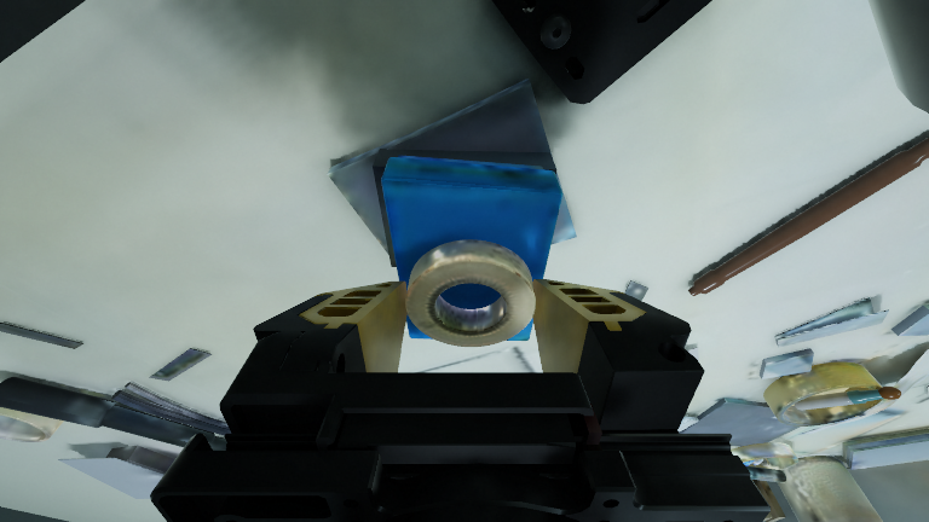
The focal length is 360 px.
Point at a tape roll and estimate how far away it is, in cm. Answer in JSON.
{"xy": [505, 320], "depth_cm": 15.3}
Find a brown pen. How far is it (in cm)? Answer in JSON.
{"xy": [883, 177], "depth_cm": 19.4}
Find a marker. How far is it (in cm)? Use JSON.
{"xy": [826, 400], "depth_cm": 34.2}
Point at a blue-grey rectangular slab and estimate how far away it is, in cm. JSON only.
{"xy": [918, 450], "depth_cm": 43.9}
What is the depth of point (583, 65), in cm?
15.5
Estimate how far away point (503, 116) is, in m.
0.18
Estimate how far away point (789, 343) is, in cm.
30.6
